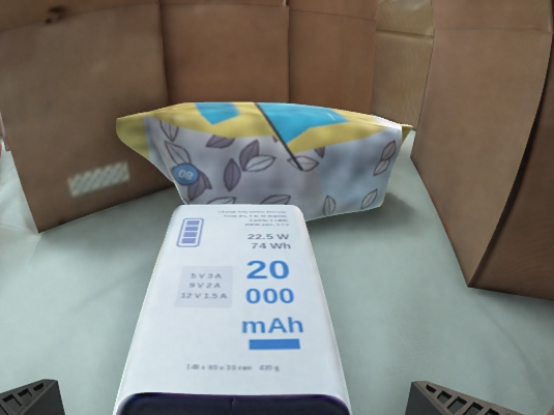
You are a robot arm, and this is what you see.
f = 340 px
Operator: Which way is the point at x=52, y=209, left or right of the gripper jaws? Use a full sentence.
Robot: The side of the gripper that the point at x=52, y=209 is on is the left.
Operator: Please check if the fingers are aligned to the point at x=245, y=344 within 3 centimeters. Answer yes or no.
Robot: yes
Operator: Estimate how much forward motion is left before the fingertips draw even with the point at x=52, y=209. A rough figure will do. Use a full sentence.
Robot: Measured along the approach axis, the fingertips are short of the point at x=52, y=209 by 5 inches.
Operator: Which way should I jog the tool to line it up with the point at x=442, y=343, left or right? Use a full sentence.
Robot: To center on the point at x=442, y=343, the arm must translate right.
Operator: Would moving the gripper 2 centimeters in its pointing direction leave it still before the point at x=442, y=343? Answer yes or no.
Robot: yes
